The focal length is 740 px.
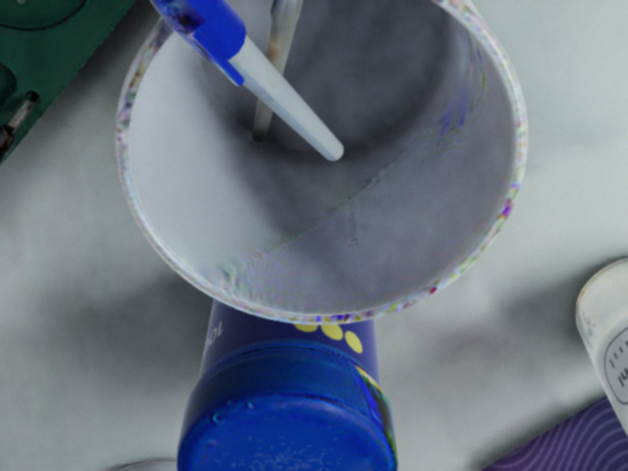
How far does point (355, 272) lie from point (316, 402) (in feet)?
0.130

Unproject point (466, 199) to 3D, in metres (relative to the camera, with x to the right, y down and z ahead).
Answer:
(0.036, -0.008, 0.175)

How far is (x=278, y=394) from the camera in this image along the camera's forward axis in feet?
0.652

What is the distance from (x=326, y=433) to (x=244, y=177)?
2.99 inches

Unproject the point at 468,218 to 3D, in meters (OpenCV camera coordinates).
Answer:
(0.036, -0.004, 0.171)

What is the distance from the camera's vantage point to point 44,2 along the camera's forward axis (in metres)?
0.199

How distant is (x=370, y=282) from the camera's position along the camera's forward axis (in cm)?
18.1

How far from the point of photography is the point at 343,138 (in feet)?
0.778

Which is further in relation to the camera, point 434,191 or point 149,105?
point 434,191

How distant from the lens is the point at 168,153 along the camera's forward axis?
18.1 cm

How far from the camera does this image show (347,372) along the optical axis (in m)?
0.212

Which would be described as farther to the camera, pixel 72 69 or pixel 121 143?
pixel 72 69

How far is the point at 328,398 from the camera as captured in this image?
0.656 ft

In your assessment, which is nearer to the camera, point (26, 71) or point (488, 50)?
point (488, 50)

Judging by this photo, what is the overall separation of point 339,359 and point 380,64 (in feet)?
0.292

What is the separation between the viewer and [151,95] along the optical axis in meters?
0.167

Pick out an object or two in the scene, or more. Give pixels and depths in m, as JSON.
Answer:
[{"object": "blue white pen", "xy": [221, 35], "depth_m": 0.128}]

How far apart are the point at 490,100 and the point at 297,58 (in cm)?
7.5
